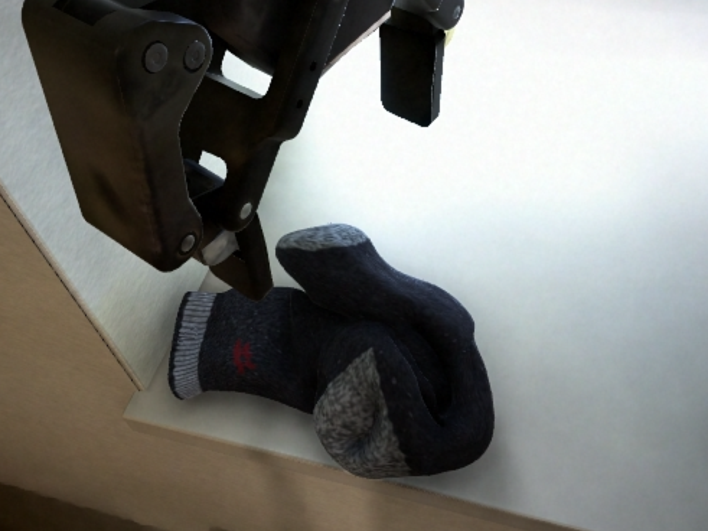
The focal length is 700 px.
Which is the closer of the two, the dark sock near 351,321 or point 622,69?
dark sock near 351,321
How far back is point 116,491 relative to point 248,287, as seen by the camera? In mm, please. Leave out the unit.
345
What's the camera's distance to point 169,521? In mm, please. Leave out the unit.
577
Please report the distance between the lens and point 364,424. In mm, please. Leave out the unit.
309
Give me the range from the camera to point 306,7. In mm, please. Leave out the unit.
151
What's the range from the camera to point 72,168? In mm, please. Leave out the unit.
150
